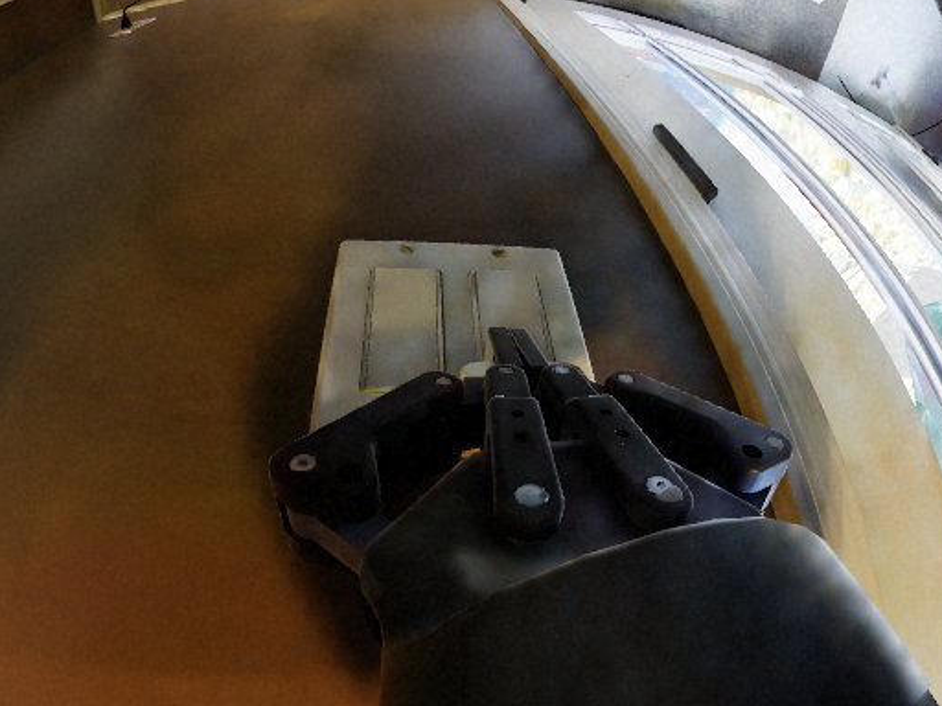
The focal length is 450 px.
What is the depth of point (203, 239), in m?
0.227
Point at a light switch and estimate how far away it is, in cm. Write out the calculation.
Pixel: (405, 339)
Edges: (370, 328), (436, 328)
Span in pixels = 436 - 370 = 66 px
True span ≈ 2.8 cm
Depth = focal length × true span / span in pixels = 450 × 2.8 / 66 = 19.1 cm
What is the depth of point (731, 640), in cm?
2.5
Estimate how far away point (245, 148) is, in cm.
29.6
